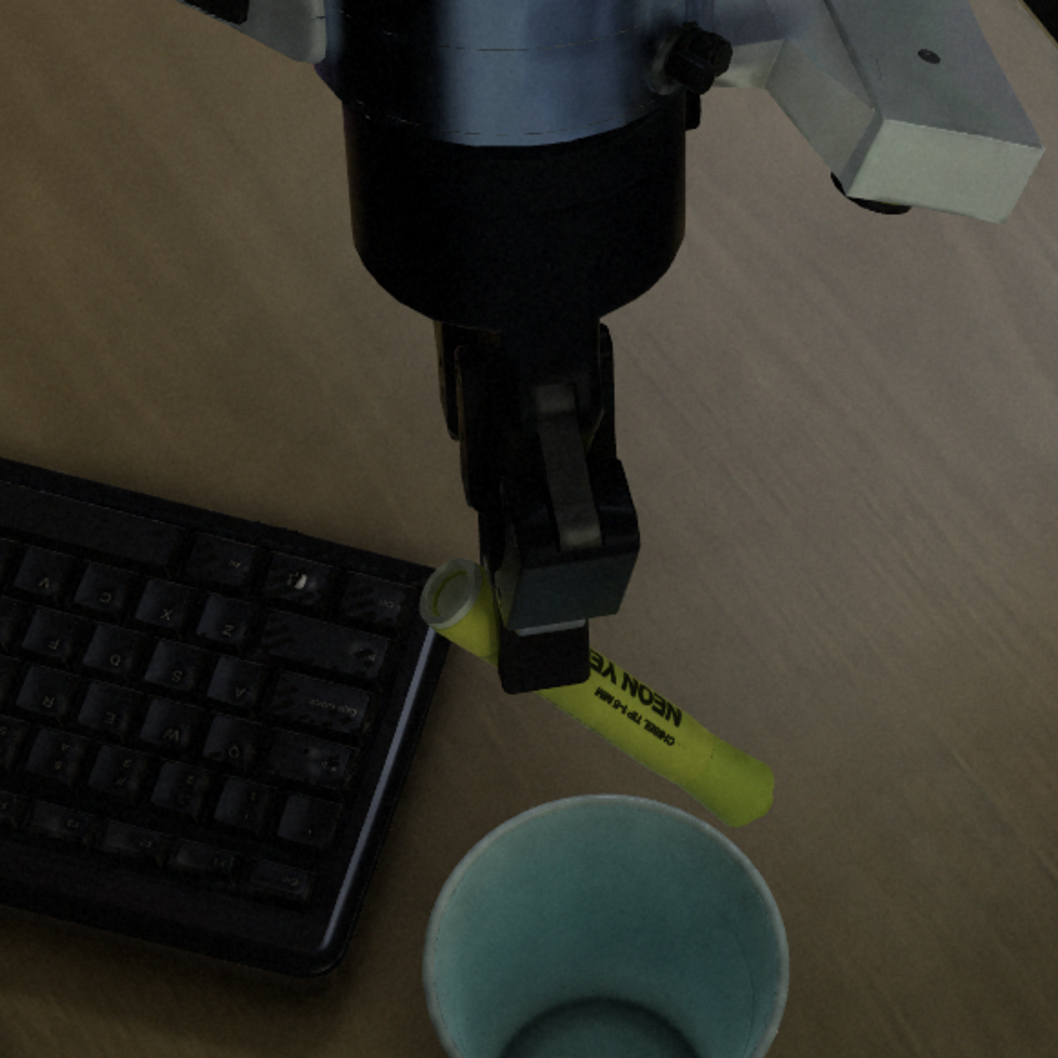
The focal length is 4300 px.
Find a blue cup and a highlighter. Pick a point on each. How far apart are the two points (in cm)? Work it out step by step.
Blue cup: pixel (569, 1022), depth ≈ 124.2 cm
Highlighter: pixel (629, 713), depth ≈ 105.5 cm
Offset across the image ≈ 9.2 cm
Depth offset = 124.2 - 105.5 = 18.7 cm
Straight-line distance = √(offset across the image² + depth offset²) = √(9.2² + 18.7²) = 20.8 cm
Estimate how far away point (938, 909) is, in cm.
126.0
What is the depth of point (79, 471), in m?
1.309
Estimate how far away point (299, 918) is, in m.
1.225
